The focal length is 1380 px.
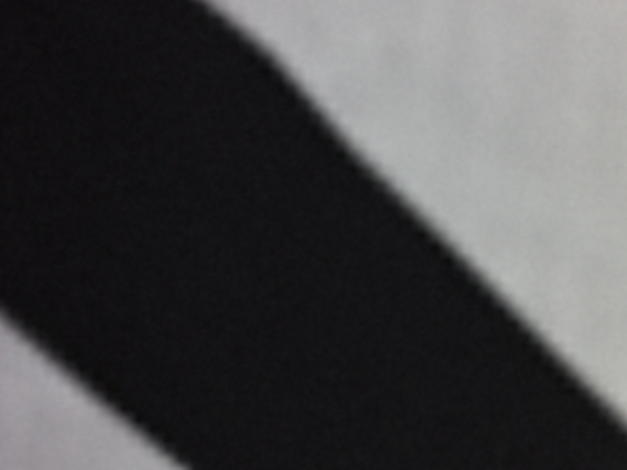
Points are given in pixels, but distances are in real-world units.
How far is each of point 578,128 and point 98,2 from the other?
13 millimetres

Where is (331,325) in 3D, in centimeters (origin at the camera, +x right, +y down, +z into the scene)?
(0.1, 0.3, 3.9)

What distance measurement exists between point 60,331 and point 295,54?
0.035 feet

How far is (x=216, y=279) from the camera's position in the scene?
0.039 m

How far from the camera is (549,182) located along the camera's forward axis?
0.120ft

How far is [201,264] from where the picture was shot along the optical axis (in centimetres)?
3.9

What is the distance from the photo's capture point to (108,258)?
1.54 inches

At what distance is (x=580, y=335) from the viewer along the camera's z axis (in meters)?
0.038

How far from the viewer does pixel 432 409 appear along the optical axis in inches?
1.57

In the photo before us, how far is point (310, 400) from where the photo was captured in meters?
0.040

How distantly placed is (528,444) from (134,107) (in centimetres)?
1.5

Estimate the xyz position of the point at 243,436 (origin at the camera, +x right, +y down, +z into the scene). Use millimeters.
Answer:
(-2, 6, 41)

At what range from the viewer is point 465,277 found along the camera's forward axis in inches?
1.50

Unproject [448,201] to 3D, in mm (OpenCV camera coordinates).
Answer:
(4, -1, 37)

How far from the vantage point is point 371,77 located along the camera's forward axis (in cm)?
3.6
